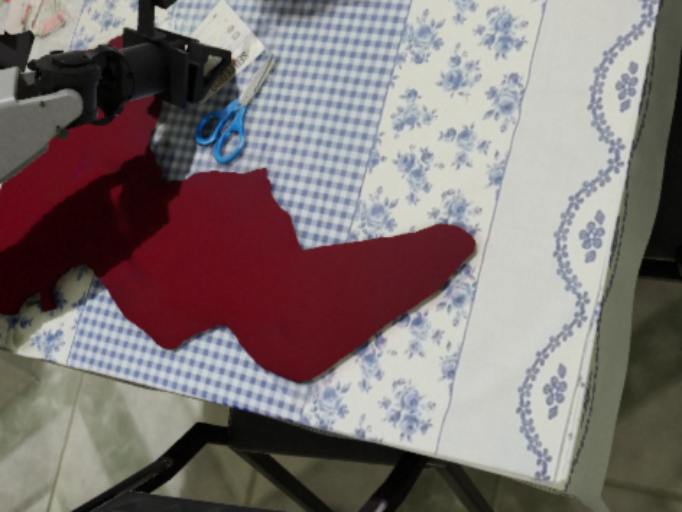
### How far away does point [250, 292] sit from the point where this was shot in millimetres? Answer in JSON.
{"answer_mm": 1040}

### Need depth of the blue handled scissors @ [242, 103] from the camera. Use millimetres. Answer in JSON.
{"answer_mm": 1116}

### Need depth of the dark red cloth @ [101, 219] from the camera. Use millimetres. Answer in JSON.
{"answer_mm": 1145}

